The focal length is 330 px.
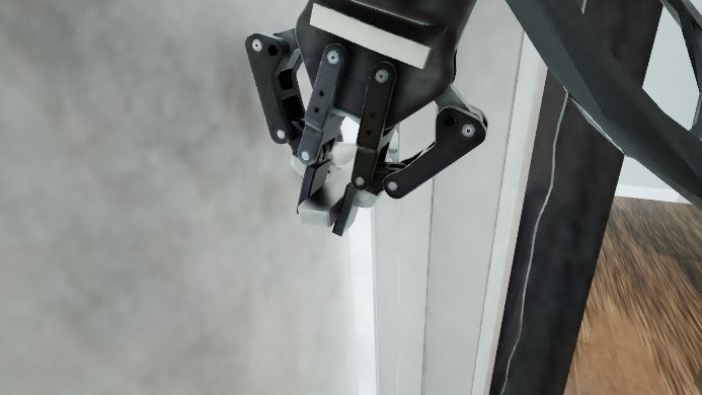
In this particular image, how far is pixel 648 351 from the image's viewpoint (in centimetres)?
117.0

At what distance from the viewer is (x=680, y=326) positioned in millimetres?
1266

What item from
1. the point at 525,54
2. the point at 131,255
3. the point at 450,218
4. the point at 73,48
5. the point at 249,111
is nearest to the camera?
the point at 73,48

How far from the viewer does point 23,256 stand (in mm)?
114

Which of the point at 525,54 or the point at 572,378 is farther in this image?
the point at 572,378

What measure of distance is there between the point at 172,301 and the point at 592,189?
0.679 metres

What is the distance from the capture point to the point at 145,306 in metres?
0.160

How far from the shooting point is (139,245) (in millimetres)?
153

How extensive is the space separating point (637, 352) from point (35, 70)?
165.3 cm

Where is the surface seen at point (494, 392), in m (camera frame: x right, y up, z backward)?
(0.324, -0.440, -0.739)

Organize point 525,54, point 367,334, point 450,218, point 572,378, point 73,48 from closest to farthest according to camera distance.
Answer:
point 73,48 → point 525,54 → point 450,218 → point 367,334 → point 572,378

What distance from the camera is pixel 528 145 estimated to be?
0.304 m

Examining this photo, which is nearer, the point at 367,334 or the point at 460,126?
the point at 460,126

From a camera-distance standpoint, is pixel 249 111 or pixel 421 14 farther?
pixel 249 111

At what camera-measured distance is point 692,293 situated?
1.427m

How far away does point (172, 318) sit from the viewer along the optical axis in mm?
175

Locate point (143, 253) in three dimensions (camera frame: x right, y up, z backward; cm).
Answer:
(-9.9, -2.7, -15.6)

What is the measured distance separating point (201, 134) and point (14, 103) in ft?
0.253

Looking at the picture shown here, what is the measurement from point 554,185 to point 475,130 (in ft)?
1.935

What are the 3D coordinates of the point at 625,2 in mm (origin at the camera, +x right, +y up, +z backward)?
(407, 289, -495)

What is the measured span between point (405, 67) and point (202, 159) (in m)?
0.118

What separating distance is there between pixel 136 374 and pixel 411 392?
1.282ft

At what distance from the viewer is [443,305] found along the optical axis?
0.383 m
